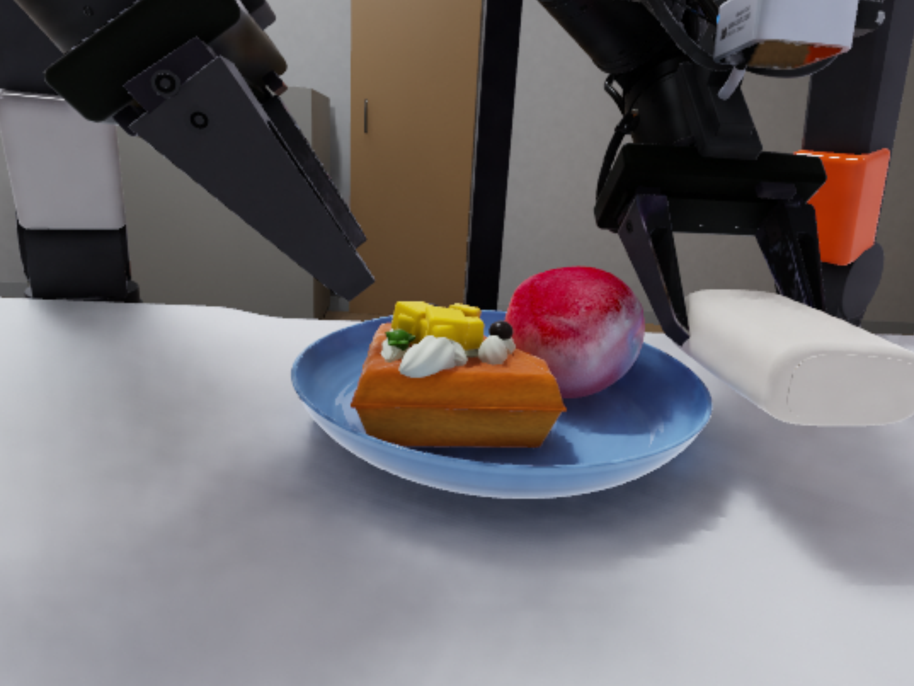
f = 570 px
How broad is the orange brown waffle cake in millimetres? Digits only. 80
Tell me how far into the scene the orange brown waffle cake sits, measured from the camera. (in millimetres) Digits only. 231
